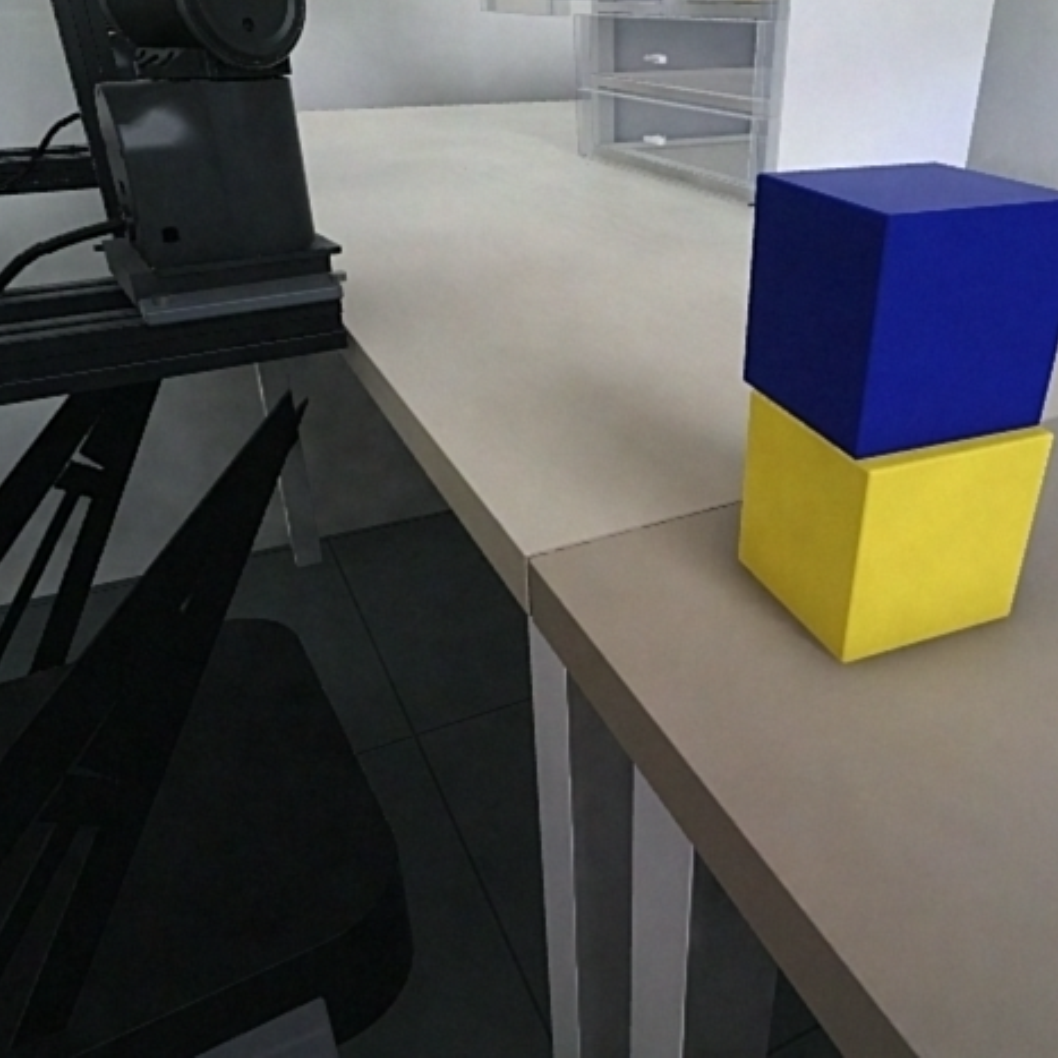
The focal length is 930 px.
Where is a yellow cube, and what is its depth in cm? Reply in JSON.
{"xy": [898, 542], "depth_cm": 24.3}
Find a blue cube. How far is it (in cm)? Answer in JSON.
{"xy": [945, 343], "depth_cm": 22.5}
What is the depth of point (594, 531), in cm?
32.0
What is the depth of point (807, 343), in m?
0.24
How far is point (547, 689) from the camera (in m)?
0.42
